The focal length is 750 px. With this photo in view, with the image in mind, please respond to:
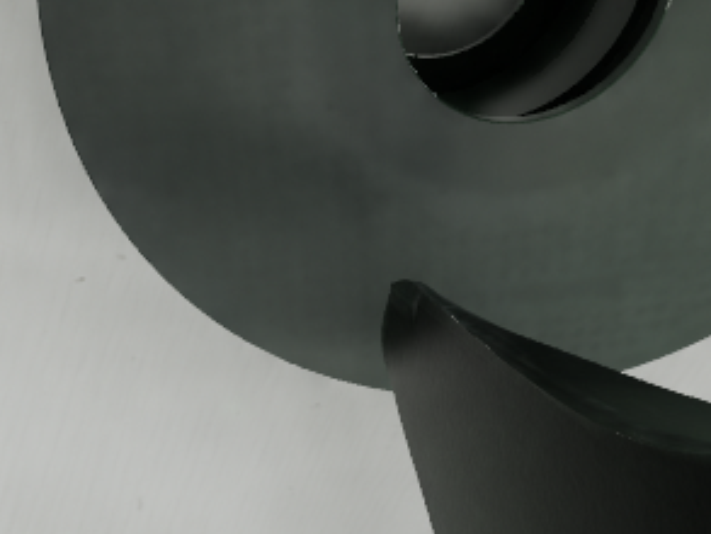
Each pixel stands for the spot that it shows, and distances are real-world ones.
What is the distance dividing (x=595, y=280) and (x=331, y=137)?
0.243 feet

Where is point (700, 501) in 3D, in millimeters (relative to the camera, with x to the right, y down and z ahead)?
(27, 19, 72)

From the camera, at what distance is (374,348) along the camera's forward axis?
0.19 metres

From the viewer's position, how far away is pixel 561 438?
9.3cm

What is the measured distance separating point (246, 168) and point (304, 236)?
0.071 feet

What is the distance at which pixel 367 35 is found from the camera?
0.510 ft

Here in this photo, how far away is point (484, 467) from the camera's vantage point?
114 millimetres

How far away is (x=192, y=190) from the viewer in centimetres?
16.4

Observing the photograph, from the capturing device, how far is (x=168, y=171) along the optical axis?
0.16m

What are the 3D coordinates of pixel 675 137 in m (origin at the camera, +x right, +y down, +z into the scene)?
(0.066, -0.029, 0.180)

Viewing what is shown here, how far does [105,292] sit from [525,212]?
13.9 cm

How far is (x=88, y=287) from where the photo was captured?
0.24m

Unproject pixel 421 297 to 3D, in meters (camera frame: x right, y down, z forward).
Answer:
(0.010, 0.005, 0.135)

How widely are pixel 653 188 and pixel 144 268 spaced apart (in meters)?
0.15

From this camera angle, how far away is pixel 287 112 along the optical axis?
160 millimetres

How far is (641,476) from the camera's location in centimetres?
8.0
